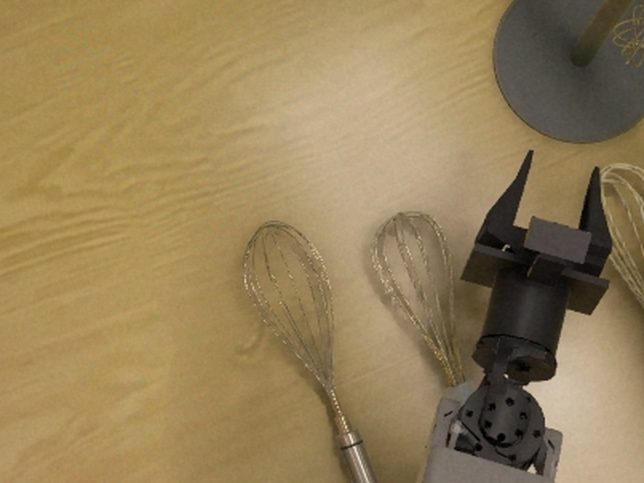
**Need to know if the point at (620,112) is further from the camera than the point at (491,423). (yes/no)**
Yes

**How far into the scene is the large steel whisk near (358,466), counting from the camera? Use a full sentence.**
The estimated depth of the large steel whisk near (358,466) from the camera is 181 centimetres.

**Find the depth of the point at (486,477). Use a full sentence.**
The point at (486,477) has a depth from the camera of 160 centimetres.

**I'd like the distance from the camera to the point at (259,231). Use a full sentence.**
Measured from the camera, the point at (259,231) is 182 centimetres away.

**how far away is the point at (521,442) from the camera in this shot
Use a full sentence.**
In this image, the depth of the point at (521,442) is roughly 164 centimetres.

